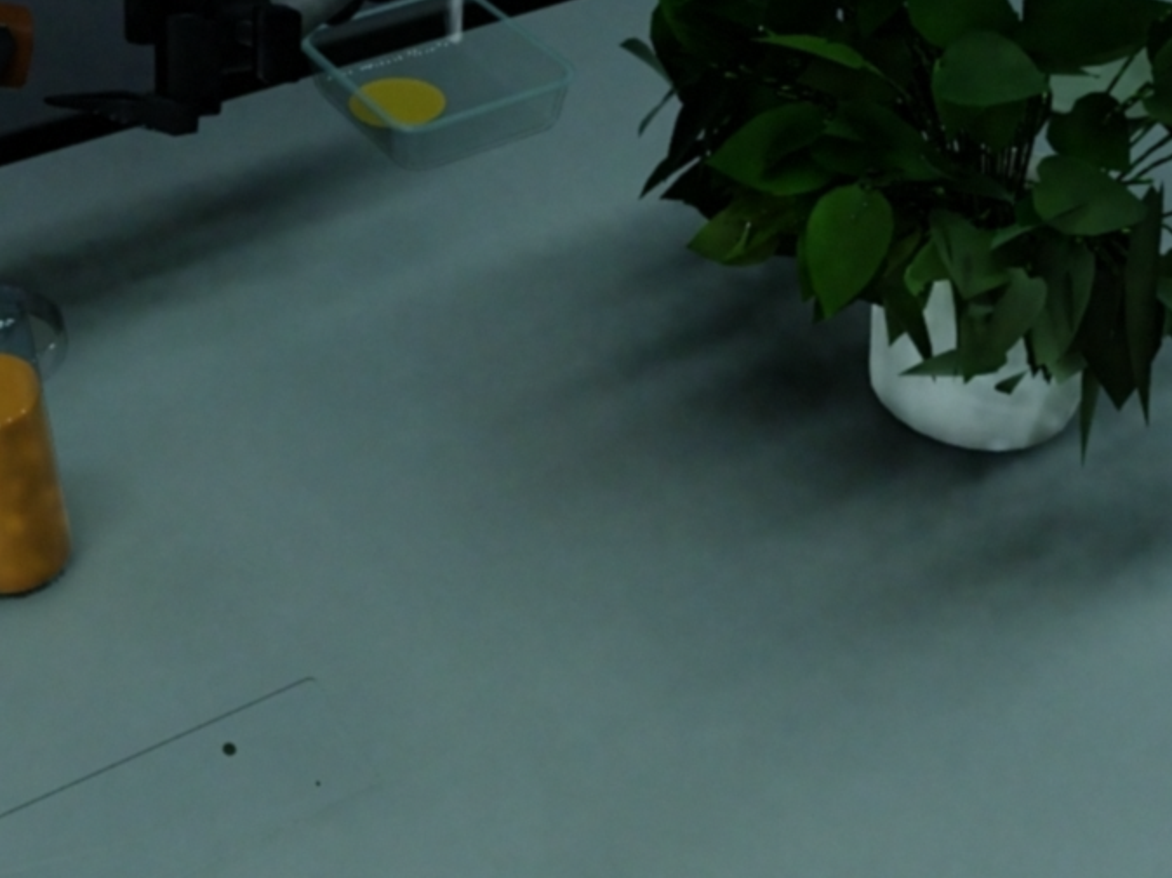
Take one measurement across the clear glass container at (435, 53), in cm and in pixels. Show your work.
Actual size ~ 17.5 cm
Edge pixels: (338, 109), (541, 41)
Size in the image = sqrt((541 - 338)**2 + (109 - 41)**2) = 214 px
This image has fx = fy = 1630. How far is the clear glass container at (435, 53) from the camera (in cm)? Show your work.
Distance from the camera = focal length * actual size / size in the image = 1630 * 17.5 / 214 = 133.3 cm
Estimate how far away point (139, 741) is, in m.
0.850
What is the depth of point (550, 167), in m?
1.274
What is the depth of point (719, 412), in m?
1.044
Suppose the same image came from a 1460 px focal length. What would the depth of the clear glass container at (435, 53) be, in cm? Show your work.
Distance from the camera = focal length * actual size / size in the image = 1460 * 17.5 / 214 = 119.4 cm
